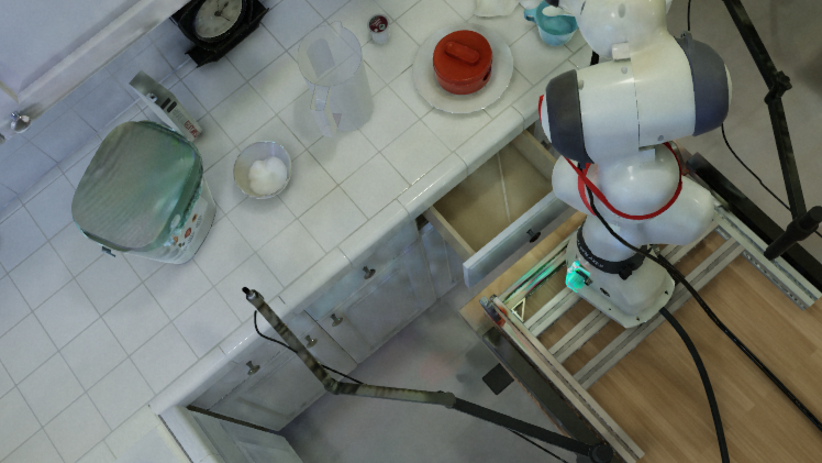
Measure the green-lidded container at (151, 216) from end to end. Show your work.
True size: about 27.9 cm
Edges: (87, 166), (210, 227)
Size in the image = sqrt((210 - 87)^2 + (227 - 166)^2) = 137 px
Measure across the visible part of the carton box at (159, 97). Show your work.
True size: about 18.5 cm
Edges: (137, 74), (196, 138)
Size in the image = sqrt((196 - 137)^2 + (138 - 74)^2) = 87 px
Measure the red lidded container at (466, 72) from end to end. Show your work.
True size: about 13.0 cm
Edges: (462, 29), (462, 94)
Size in the image = 94 - 29 = 65 px
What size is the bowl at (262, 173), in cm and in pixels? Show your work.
True size: about 12.1 cm
Edges: (262, 140), (262, 199)
Size in the image = 199 - 140 = 59 px
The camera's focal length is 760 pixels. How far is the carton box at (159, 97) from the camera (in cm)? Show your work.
Depth = focal length * true size / size in the image = 760 * 18.5 / 87 = 161.6 cm
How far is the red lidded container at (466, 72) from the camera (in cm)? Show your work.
Depth = focal length * true size / size in the image = 760 * 13.0 / 65 = 152.0 cm
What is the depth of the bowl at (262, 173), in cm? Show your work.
Depth = focal length * true size / size in the image = 760 * 12.1 / 59 = 155.9 cm
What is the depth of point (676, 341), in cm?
153.1
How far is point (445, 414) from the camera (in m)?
2.36
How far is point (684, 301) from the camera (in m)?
1.51
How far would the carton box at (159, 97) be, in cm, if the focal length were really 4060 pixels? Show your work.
Depth = focal length * true size / size in the image = 4060 * 18.5 / 87 = 863.3 cm
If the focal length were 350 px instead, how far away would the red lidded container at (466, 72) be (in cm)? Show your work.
Depth = focal length * true size / size in the image = 350 * 13.0 / 65 = 70.0 cm
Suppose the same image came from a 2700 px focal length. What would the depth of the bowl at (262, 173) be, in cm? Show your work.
Depth = focal length * true size / size in the image = 2700 * 12.1 / 59 = 553.7 cm
